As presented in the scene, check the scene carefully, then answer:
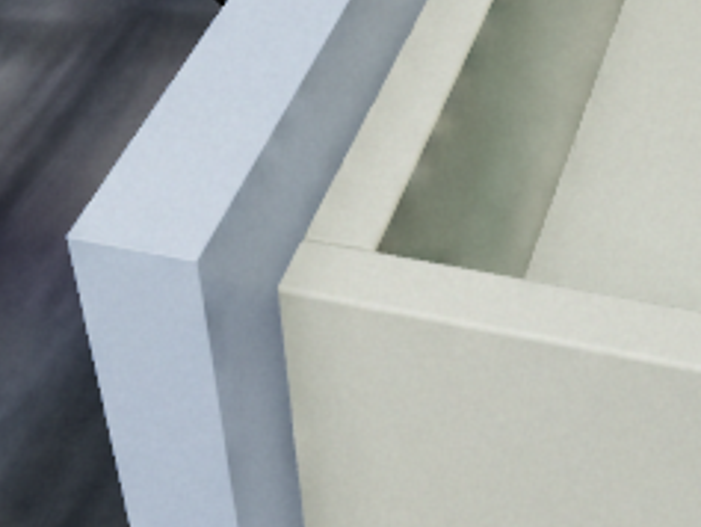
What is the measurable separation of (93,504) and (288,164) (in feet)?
3.283

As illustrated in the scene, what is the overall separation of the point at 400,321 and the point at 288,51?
0.044 metres

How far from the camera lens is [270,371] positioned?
0.257m

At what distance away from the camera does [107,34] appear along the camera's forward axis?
5.475 ft

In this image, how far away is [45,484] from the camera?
1.231 metres

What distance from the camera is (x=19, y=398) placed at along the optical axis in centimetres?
129.8

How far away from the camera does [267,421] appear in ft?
0.853

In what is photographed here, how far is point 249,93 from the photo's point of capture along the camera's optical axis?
0.802ft

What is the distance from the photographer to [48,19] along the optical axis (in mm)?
1697

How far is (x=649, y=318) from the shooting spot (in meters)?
0.242

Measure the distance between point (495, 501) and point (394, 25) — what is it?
0.084 metres

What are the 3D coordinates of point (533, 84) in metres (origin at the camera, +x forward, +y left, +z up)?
(0.362, -0.040, 0.039)

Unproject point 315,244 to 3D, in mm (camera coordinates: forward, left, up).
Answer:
(258, 6, 3)

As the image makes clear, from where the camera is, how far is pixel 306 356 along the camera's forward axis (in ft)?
0.852

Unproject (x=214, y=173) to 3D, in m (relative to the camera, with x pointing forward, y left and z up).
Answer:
(0.231, 0.019, 0.013)
